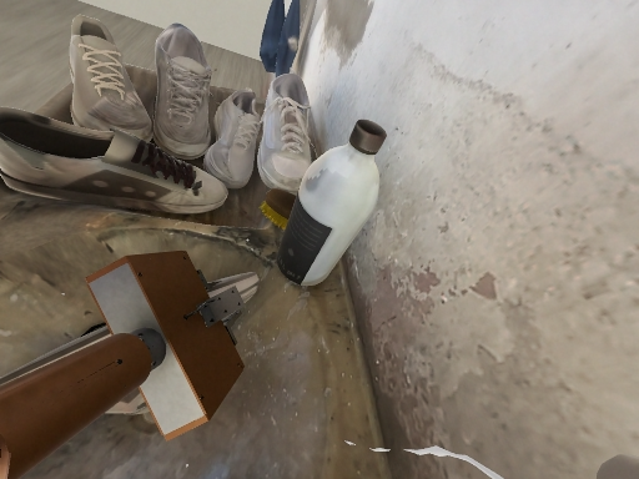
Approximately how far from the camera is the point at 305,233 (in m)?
0.293

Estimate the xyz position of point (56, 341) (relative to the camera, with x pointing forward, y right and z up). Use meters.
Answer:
(0.331, -0.360, -0.139)

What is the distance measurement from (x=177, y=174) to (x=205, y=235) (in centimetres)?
11.5

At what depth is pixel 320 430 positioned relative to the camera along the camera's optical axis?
0.287 m

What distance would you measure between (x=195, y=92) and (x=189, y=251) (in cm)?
34.7

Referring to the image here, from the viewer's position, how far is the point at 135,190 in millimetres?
373

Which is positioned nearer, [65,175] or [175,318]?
[175,318]

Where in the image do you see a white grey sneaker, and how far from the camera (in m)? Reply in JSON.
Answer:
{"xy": [286, 152], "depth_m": 0.474}

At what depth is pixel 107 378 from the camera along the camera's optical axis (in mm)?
147

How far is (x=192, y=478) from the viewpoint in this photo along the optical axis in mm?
314

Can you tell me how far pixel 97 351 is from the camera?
155 millimetres

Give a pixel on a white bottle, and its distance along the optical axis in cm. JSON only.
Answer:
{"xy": [318, 230], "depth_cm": 27.8}

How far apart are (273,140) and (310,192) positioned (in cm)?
29.0

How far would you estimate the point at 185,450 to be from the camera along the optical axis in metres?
0.337

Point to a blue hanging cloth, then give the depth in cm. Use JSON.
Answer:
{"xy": [288, 51], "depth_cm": 85.0}

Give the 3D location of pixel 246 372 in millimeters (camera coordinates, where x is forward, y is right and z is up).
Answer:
(394, -119, -217)

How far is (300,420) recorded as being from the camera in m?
0.319

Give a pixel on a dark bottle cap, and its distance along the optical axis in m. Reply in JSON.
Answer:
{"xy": [368, 137], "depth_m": 0.221}

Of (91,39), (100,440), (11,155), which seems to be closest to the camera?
(11,155)

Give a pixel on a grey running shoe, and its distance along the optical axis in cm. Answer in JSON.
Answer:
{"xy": [179, 44], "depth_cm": 55.0}

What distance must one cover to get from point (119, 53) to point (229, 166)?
0.251 m

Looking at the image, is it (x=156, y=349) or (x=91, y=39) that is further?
(x=91, y=39)
